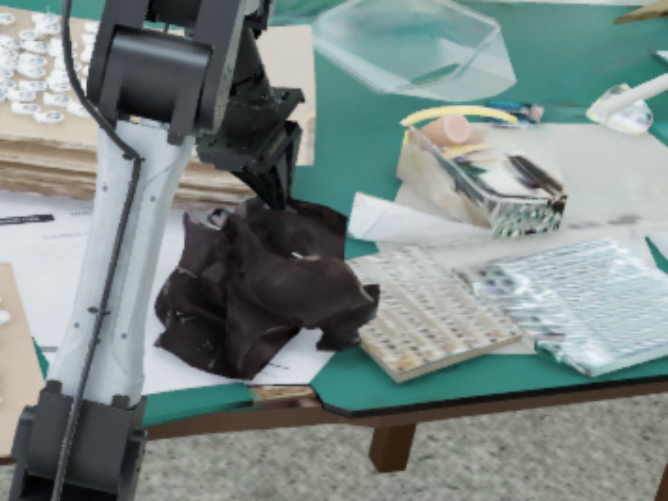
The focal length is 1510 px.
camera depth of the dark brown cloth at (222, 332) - 1.43 meters.
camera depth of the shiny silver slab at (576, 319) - 1.57 meters.
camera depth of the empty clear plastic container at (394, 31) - 2.10 meters.
